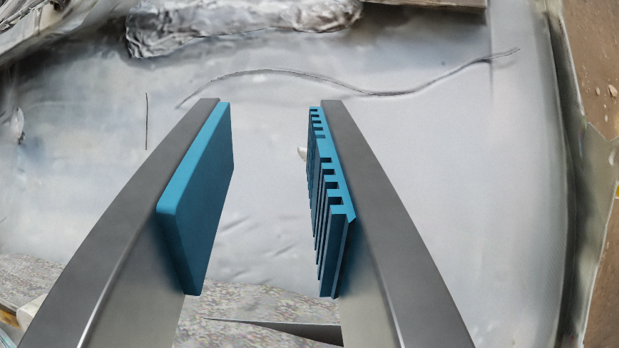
Find the gripper displacement, left-right and up-down in the camera view, that aligns it with the point at (x=270, y=314).
Answer:
Left 7 mm, then down 133 mm
Fingertips to the point at (x=45, y=118), what's the distance?
Answer:
276 mm
Distance the end effector must still advance to come level with the point at (x=270, y=314)?
Answer:
25 mm
